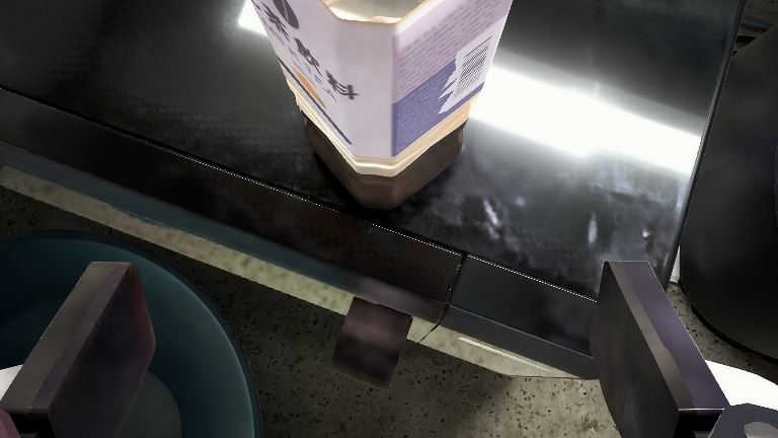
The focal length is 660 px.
Q: In gripper-forward terms, how far away is pixel (535,177) from the tips?
A: The approach depth from the fingertips to pixel (535,177) is about 16 cm.
Q: In the approach direction, what's the distance between the fingertips and pixel (215,353)?
A: Moving straight along its axis, the tool tip reaches the level of pixel (215,353) after 27 cm.
Q: Please estimate how far pixel (744,183) lies ahead of the gripper tips along its pointing axis.
A: Measured along the approach axis, the fingertips are short of pixel (744,183) by 30 cm.
